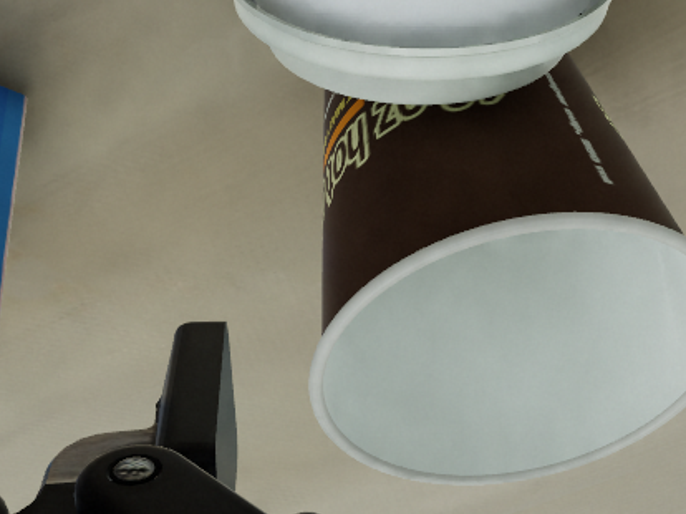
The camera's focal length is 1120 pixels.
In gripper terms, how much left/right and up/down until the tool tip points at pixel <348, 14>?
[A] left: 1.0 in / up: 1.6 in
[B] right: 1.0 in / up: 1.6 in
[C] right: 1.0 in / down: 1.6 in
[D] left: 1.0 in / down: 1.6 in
A
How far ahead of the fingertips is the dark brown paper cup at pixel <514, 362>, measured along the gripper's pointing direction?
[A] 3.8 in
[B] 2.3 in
A
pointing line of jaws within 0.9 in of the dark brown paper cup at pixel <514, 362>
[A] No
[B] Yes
A
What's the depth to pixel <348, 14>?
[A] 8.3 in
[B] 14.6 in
A
